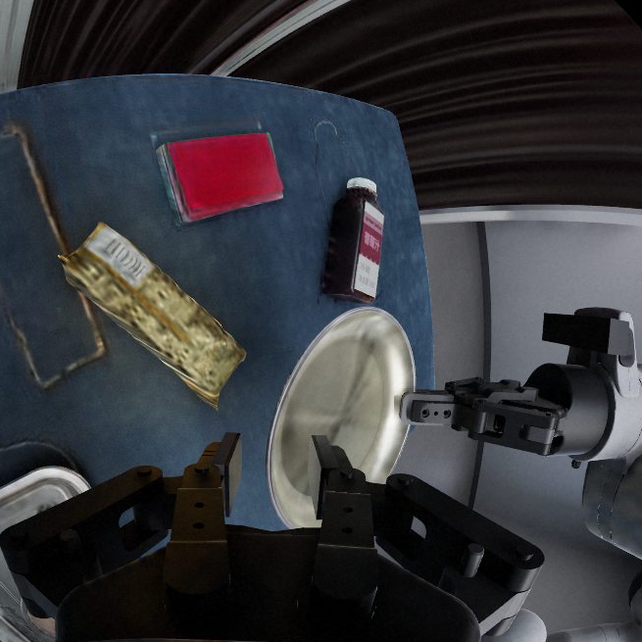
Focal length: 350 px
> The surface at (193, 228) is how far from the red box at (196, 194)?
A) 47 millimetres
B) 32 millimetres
B
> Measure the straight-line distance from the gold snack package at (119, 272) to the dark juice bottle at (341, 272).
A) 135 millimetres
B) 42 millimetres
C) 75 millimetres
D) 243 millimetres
D
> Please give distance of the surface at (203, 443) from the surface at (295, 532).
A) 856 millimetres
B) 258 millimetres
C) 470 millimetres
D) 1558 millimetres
B
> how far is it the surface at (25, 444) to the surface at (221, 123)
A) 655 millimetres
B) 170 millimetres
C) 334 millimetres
C
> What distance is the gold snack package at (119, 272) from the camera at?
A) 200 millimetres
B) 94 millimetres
A
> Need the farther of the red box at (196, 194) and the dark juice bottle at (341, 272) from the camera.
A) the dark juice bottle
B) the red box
A
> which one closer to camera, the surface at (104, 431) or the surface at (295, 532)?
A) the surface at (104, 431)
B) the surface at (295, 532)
B
